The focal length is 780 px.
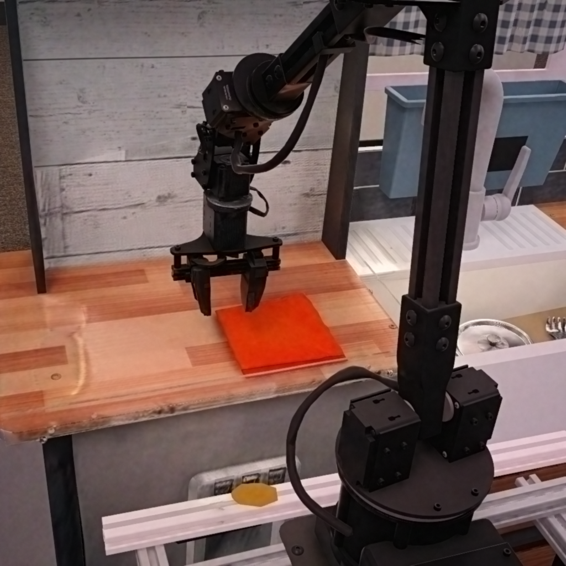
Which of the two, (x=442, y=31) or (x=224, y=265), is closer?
(x=442, y=31)

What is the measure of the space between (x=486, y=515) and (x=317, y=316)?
0.268 metres

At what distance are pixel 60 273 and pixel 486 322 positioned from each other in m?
0.494

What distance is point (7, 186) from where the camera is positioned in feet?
6.980

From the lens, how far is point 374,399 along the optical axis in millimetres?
456

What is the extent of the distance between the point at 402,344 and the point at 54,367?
368 mm

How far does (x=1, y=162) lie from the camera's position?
2251 mm

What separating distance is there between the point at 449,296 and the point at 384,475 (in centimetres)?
11.3

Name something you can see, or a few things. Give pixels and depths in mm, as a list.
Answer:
- fork (553, 330): 968 mm
- tap lever (516, 175): 925 mm

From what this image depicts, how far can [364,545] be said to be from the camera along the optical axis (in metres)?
0.486

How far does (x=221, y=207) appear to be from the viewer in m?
0.641

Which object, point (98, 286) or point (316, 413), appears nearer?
point (316, 413)

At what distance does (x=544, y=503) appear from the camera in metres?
0.604

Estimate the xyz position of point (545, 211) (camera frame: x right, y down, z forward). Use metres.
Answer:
(0.355, -0.096, 1.046)

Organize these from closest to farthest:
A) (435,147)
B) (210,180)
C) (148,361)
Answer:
(435,147)
(210,180)
(148,361)

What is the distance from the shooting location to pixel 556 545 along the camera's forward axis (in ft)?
2.007

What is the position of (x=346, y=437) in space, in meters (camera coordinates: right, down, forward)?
(0.037, 0.091, 0.458)

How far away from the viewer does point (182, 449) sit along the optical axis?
71.8 centimetres
